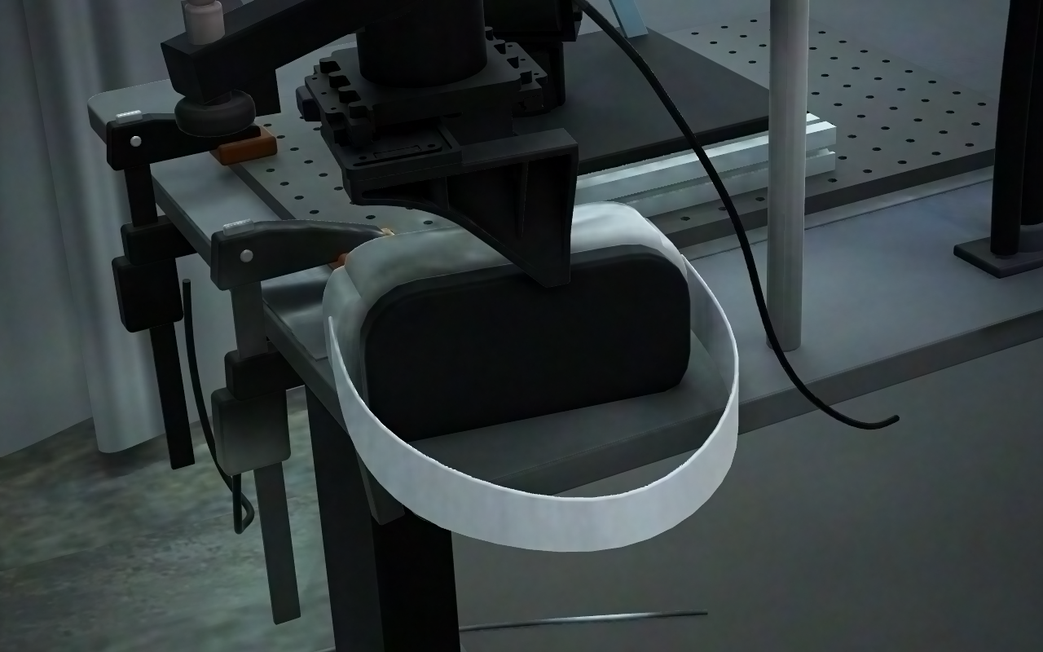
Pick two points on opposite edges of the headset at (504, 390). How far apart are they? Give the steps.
Physical span ≈ 19.0 cm
Opposite edges: (343, 417), (738, 353)
Span in the image = sqrt((738 - 343)^2 + (417 - 353)^2) = 400 px
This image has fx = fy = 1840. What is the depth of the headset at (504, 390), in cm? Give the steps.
Depth = focal length * physical span / span in the image = 1840 * 19.0 / 400 = 87.4 cm
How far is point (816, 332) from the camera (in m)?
0.94
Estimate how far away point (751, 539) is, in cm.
252.7
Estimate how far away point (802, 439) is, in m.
2.75
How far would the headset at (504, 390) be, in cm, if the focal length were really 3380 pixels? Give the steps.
Depth = focal length * physical span / span in the image = 3380 * 19.0 / 400 = 160.6 cm
